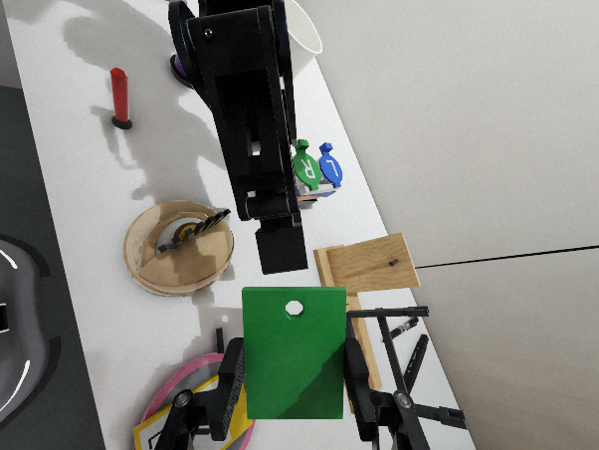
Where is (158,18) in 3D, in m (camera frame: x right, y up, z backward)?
(-0.187, 0.276, -0.249)

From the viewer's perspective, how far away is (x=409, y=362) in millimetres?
375

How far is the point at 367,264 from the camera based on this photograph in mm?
268

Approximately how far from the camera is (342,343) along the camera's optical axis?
4.18 inches

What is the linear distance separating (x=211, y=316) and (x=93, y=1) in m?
0.36

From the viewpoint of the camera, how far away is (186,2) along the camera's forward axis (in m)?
0.28

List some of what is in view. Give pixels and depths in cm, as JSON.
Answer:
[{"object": "plunger", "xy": [119, 77], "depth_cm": 14.8}, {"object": "stand", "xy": [376, 262], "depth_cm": 26.1}, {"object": "lidded container", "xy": [325, 167], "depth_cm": 25.6}, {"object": "pink rimmed disc", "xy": [201, 371], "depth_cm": 17.3}, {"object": "green card", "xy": [285, 341], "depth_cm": 10.6}, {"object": "black marker pen", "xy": [418, 353], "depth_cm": 38.6}]

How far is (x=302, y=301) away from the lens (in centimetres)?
10.2

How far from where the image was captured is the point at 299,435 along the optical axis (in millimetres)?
219

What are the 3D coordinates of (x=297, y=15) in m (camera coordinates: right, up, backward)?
(-0.003, 0.303, -0.272)

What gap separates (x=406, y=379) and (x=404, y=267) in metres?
0.24

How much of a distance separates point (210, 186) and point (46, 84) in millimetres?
153

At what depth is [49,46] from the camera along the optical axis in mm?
172

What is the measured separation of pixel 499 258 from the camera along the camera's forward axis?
34.6cm

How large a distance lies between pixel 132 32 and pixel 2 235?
778mm

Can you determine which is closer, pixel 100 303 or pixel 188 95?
pixel 100 303

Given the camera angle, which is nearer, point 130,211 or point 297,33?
point 130,211

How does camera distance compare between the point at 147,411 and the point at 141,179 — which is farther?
the point at 141,179
